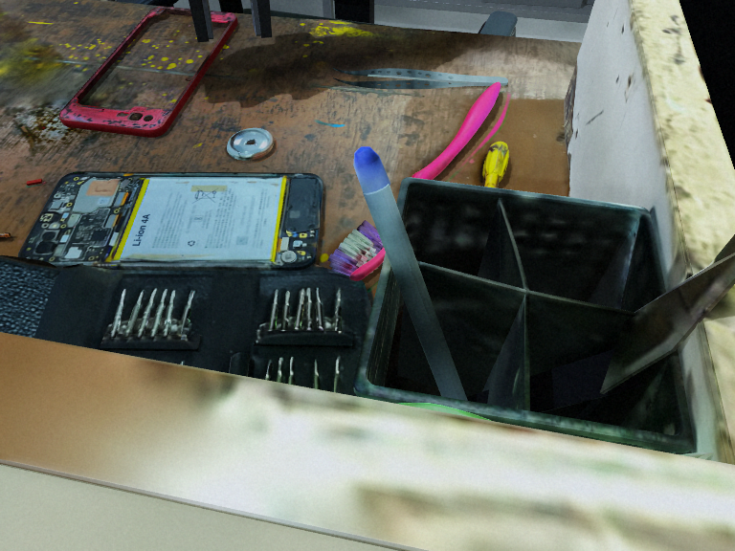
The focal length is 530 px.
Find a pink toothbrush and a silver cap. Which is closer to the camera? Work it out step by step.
Pink toothbrush: pixel (351, 247), depth ≈ 28.0 cm
Silver cap: pixel (246, 139), depth ≈ 34.3 cm
Compare the depths: 28.0 < 34.3
Closer to the camera: pink toothbrush
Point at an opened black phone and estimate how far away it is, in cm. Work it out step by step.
Position in the image: (122, 219)
Edges: (36, 220), (320, 220)
Span in the image = 320 − 36 = 284 px
Real span ≈ 15.8 cm
Depth = focal length × real span ÷ span in the image = 530 × 15.8 ÷ 284 = 29.5 cm
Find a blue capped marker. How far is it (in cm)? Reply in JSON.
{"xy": [443, 360], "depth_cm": 18.3}
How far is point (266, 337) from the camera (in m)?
0.25
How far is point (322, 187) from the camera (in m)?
0.32
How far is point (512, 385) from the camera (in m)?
0.16
